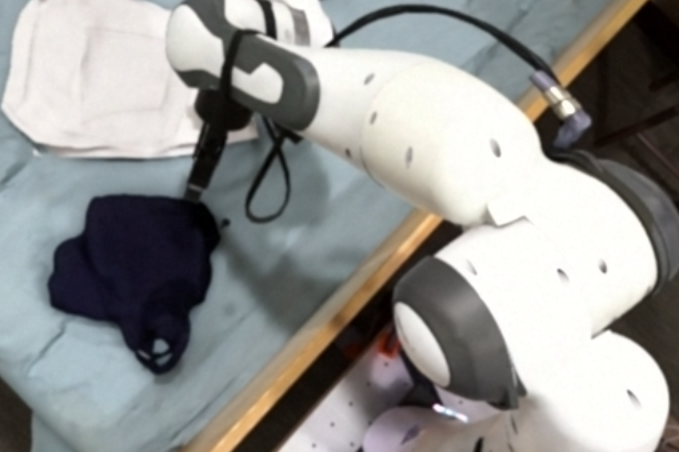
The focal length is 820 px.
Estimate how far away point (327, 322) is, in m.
1.051
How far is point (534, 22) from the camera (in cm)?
137.3
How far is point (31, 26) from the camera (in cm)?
118.6
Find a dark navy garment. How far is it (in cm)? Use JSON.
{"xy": [140, 279], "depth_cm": 114.6}
